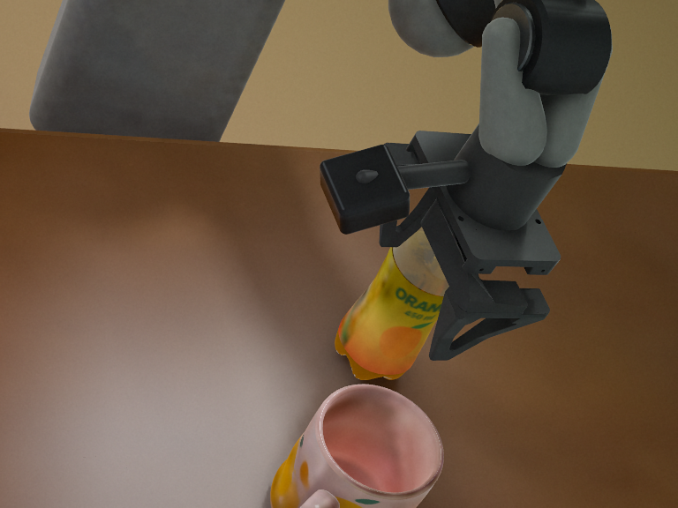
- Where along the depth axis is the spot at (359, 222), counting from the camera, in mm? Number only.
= 944
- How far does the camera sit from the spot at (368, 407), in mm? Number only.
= 1178
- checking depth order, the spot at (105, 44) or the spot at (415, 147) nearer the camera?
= spot at (415, 147)
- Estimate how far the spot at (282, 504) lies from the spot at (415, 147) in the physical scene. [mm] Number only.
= 295
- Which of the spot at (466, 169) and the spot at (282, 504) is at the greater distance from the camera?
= spot at (282, 504)
